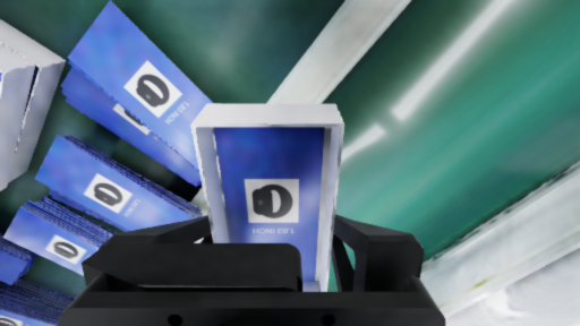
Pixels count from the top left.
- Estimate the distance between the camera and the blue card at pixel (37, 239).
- 31.6 centimeters.
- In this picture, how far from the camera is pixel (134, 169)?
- 30.0 centimeters.
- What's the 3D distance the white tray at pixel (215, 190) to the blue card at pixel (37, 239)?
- 28.9 centimeters.
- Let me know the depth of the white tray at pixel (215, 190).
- 16.5 centimeters.
